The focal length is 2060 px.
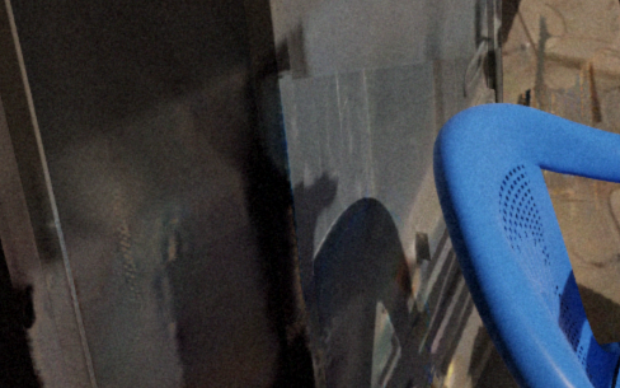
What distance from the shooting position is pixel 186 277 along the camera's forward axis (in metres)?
2.021

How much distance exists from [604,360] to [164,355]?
1.525ft

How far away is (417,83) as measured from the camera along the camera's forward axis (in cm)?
221.9

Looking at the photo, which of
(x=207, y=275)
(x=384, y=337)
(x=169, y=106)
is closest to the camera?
(x=169, y=106)

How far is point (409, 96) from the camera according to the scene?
7.230 feet

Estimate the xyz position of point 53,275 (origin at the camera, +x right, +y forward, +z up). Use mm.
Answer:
(-253, 2030, -80)

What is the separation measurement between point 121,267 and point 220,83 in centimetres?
27.1

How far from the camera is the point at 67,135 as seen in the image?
6.267ft

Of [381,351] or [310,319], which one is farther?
[381,351]

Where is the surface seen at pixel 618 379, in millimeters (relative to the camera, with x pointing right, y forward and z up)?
(325, 2172, -196)

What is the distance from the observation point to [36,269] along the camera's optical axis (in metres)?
2.035

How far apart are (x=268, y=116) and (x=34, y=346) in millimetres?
427

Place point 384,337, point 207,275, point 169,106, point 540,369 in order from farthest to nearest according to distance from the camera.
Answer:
point 384,337 > point 207,275 > point 169,106 > point 540,369

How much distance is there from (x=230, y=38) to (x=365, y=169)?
1.164 feet

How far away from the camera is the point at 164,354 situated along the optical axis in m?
2.103

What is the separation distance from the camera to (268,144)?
187.5cm

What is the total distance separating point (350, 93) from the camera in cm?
202.3

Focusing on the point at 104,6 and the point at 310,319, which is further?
the point at 310,319

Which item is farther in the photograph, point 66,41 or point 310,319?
point 310,319

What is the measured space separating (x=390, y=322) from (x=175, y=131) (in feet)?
1.704

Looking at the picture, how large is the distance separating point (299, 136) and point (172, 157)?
0.392 ft

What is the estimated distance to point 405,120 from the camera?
2.209m

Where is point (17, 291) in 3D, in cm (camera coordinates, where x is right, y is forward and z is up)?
(-29.4, 206.2, -9.8)
